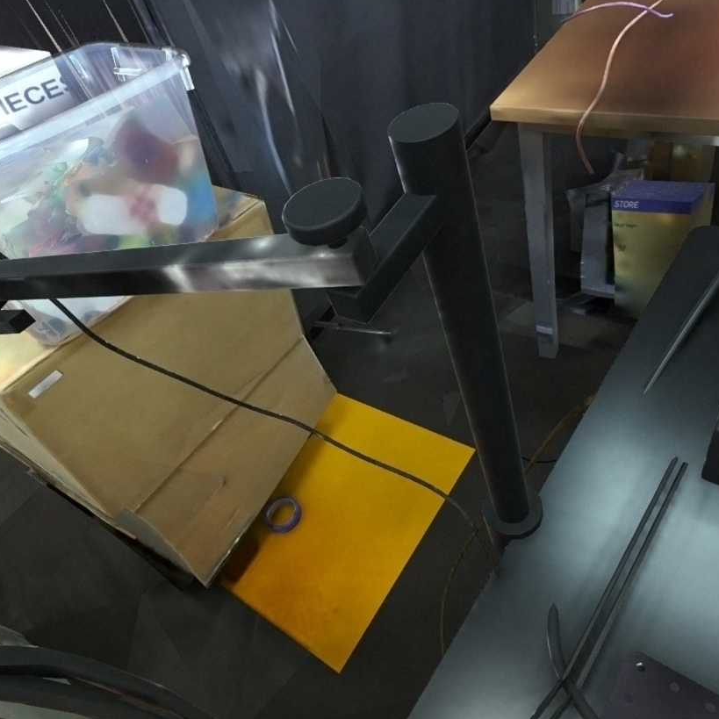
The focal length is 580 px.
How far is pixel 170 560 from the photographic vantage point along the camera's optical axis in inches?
55.37

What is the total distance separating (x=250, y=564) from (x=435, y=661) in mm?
524

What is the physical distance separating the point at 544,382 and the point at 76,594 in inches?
54.14

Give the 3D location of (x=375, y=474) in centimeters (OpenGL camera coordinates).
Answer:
(4.3, -30.4, -154.2)

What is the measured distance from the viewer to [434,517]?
55.62 inches

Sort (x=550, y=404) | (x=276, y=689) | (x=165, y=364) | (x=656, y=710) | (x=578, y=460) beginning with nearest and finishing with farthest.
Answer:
(x=656, y=710), (x=578, y=460), (x=165, y=364), (x=276, y=689), (x=550, y=404)

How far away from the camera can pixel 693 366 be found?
631 mm

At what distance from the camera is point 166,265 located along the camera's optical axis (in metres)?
0.293

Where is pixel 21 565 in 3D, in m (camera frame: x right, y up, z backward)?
(-0.962, -0.588, -1.703)

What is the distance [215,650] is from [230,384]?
0.640 meters

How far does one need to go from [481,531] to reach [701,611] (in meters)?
0.893

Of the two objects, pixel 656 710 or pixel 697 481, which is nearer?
pixel 656 710

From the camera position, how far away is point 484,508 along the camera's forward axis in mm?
586

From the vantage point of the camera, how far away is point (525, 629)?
514 mm

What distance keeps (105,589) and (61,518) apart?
330 millimetres

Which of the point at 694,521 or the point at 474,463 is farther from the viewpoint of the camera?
the point at 474,463

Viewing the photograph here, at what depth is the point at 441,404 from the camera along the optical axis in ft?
5.333

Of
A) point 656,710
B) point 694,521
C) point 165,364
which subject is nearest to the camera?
point 656,710

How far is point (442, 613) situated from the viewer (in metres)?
1.123

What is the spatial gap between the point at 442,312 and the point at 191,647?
1320 mm

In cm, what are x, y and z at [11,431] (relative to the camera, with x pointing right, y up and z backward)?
(-62.0, -12.9, -106.6)

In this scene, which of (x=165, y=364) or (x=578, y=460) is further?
(x=165, y=364)

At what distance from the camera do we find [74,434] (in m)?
0.964
